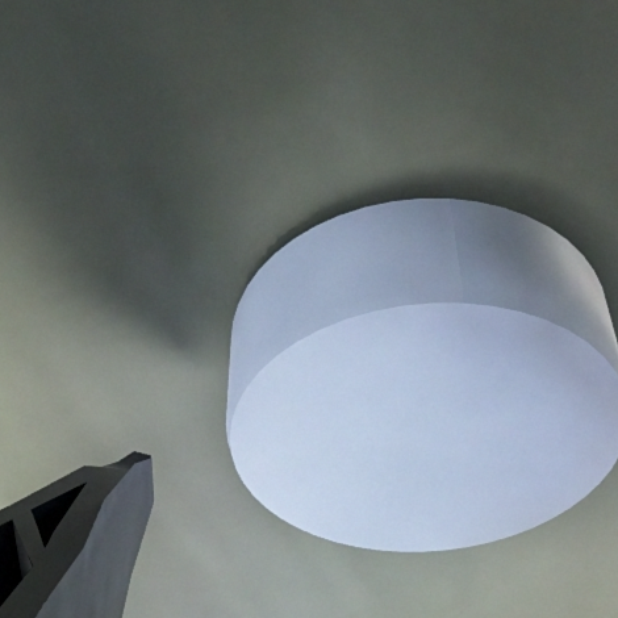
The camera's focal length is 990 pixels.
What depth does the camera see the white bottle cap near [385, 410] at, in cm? 7.9 cm.
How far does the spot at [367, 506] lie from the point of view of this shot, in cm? 8.9 cm.
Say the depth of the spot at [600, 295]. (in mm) 83 mm.
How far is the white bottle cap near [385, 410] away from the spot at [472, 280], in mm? 13 mm.
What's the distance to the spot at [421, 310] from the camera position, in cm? 7.2 cm.
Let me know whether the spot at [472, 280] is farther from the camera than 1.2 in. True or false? True.
